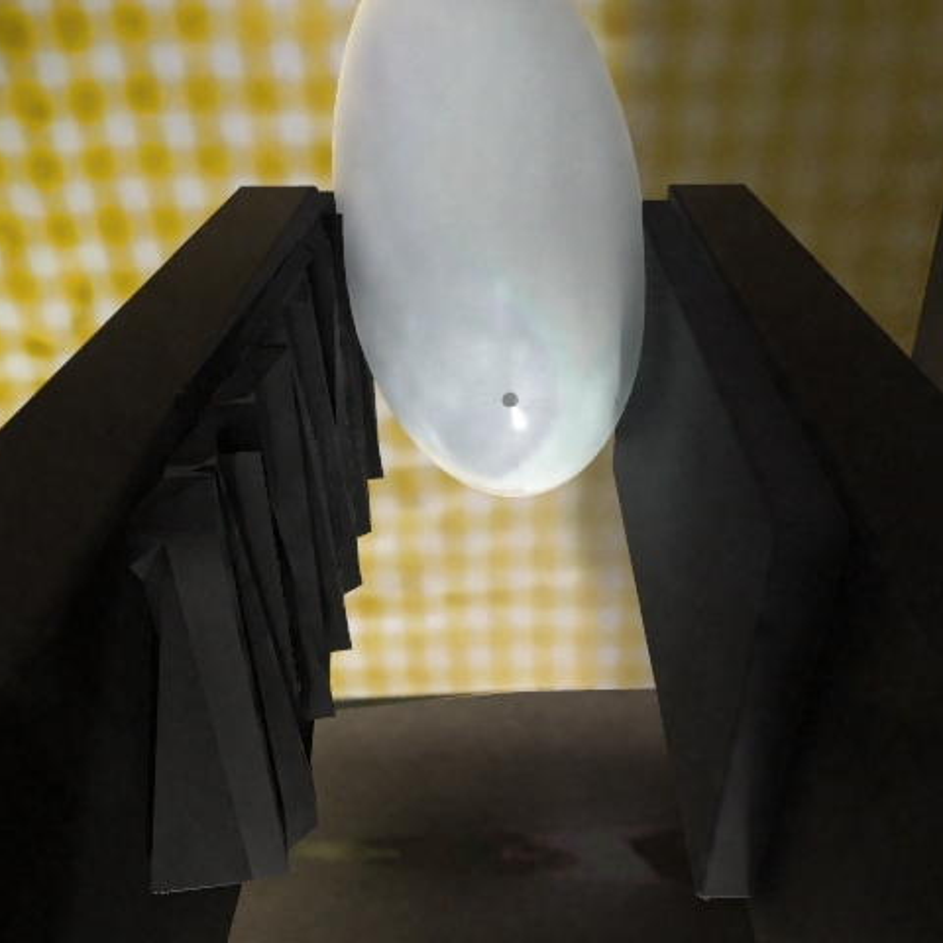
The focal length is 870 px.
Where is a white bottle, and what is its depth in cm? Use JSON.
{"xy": [490, 109], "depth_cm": 5.7}
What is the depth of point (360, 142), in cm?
6.2
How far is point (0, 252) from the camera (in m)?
0.302
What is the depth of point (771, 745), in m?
0.042
